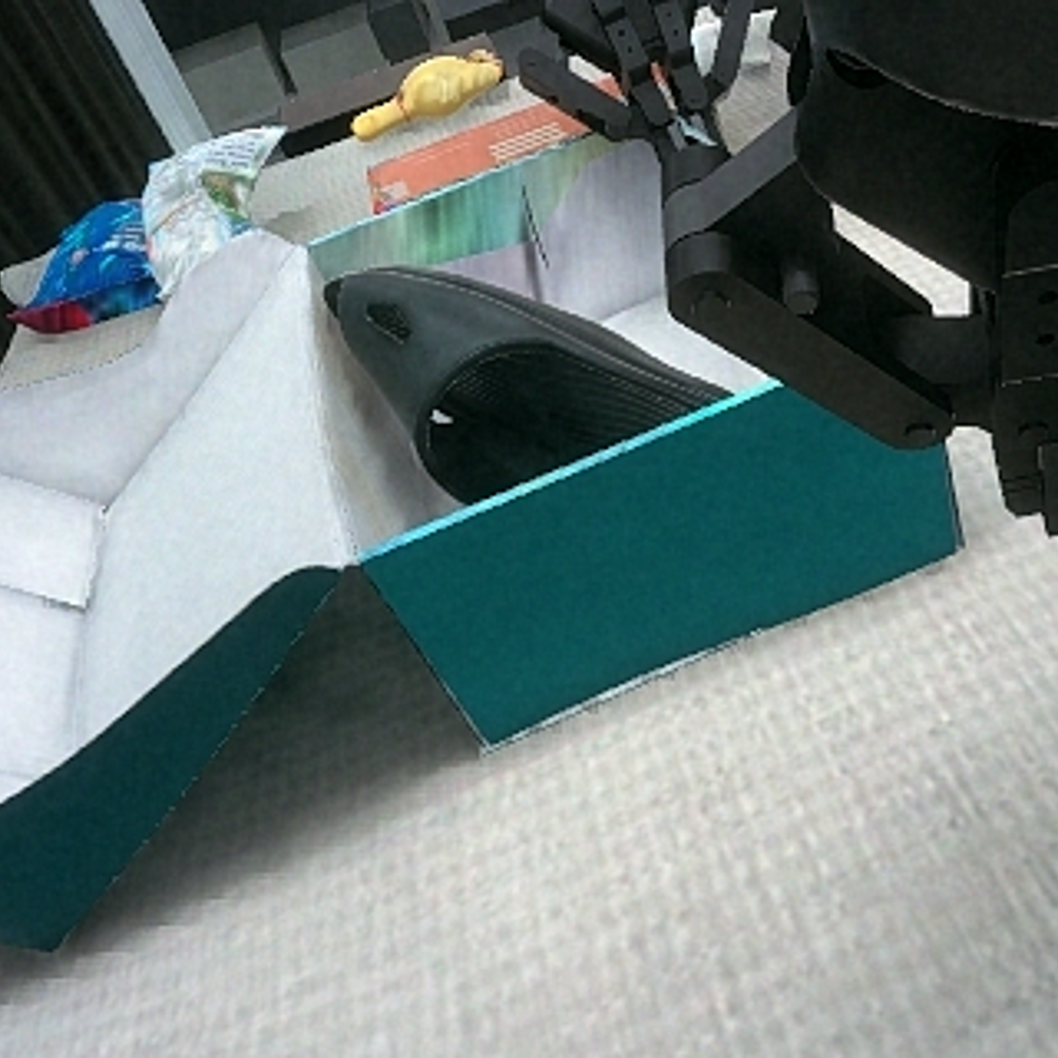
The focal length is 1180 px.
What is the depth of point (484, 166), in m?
0.72
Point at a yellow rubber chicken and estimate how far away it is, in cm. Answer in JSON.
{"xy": [431, 90], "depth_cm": 97.0}
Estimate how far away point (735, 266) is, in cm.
15.8
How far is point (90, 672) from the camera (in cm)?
51.3
